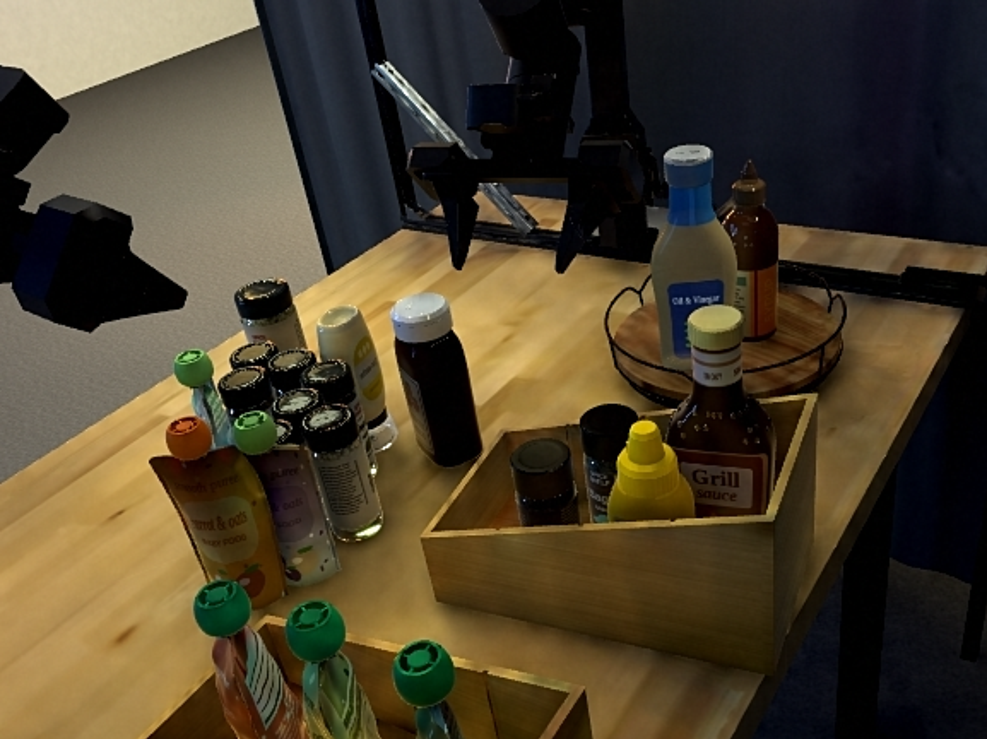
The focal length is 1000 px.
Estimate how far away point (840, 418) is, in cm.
90.8
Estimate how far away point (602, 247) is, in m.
1.214
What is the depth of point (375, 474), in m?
0.925
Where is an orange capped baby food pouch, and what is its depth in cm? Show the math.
Location: (228, 503)
Edges: (190, 541), (268, 503)
Size in the image = √((268 - 190)² + (541 - 503)²) = 87 px
Actual size ≈ 6.9 cm
Depth = focal length · actual size / size in the image = 1000 · 6.9 / 87 = 79.3 cm
